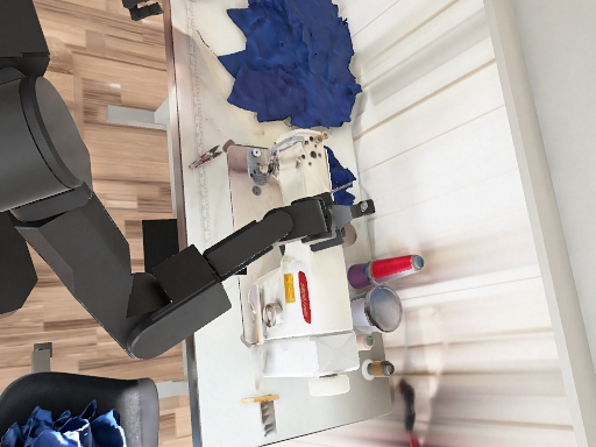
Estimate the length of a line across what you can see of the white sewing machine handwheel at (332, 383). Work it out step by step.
Real span ≈ 7.9 cm
Opposite edges: (309, 387), (348, 382)
Span in pixels = √((348 − 309)² + (387 − 382)²) = 39 px
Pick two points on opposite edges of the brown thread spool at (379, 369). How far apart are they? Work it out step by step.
Real span ≈ 7.2 cm
Opposite edges: (366, 369), (394, 369)
Span in pixels = 394 − 366 = 28 px
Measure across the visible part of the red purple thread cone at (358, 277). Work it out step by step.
Real span ≈ 6.5 cm
Opposite edges: (355, 264), (361, 288)
Span in pixels = √((361 − 355)² + (288 − 264)²) = 25 px
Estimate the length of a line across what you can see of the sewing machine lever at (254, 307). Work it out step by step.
Real span ≈ 12.7 cm
Opposite edges: (251, 285), (261, 343)
Span in pixels = √((261 − 251)² + (343 − 285)²) = 59 px
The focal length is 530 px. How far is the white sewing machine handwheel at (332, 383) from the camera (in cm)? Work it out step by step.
Depth = focal length × real span / span in pixels = 530 × 7.9 / 39 = 107.4 cm
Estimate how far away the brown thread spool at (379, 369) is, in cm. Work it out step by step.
Depth = focal length × real span / span in pixels = 530 × 7.2 / 28 = 136.3 cm
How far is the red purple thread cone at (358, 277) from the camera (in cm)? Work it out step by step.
Depth = focal length × real span / span in pixels = 530 × 6.5 / 25 = 137.8 cm
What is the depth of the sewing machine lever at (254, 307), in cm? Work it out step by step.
Depth = focal length × real span / span in pixels = 530 × 12.7 / 59 = 114.1 cm
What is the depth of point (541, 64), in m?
1.122
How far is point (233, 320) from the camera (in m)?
1.186
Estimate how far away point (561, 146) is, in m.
1.082
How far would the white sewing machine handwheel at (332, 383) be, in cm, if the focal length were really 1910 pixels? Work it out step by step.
Depth = focal length × real span / span in pixels = 1910 × 7.9 / 39 = 386.9 cm
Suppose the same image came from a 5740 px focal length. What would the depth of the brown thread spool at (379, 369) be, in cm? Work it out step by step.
Depth = focal length × real span / span in pixels = 5740 × 7.2 / 28 = 1476.0 cm
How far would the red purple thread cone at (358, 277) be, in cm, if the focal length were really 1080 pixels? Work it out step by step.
Depth = focal length × real span / span in pixels = 1080 × 6.5 / 25 = 280.8 cm
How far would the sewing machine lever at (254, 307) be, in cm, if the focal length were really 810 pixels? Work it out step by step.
Depth = focal length × real span / span in pixels = 810 × 12.7 / 59 = 174.4 cm
